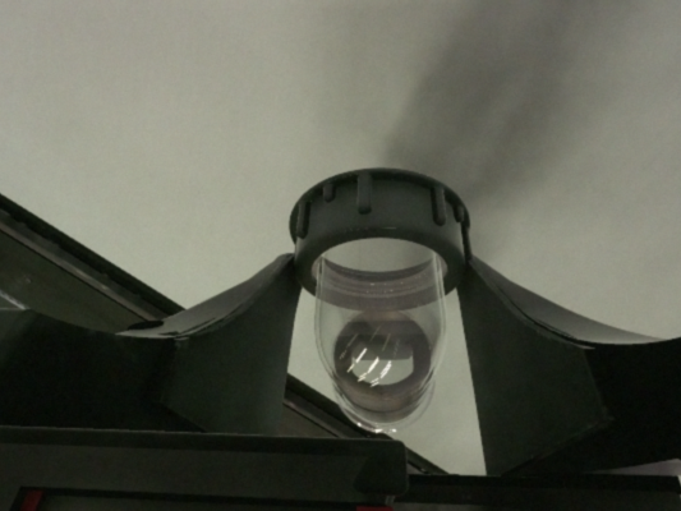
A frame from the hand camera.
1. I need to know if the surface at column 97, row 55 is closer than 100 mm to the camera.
nope
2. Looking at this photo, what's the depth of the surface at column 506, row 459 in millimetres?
92 mm
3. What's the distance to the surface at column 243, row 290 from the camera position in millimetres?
105 mm
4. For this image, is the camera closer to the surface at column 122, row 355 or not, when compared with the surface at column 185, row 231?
yep
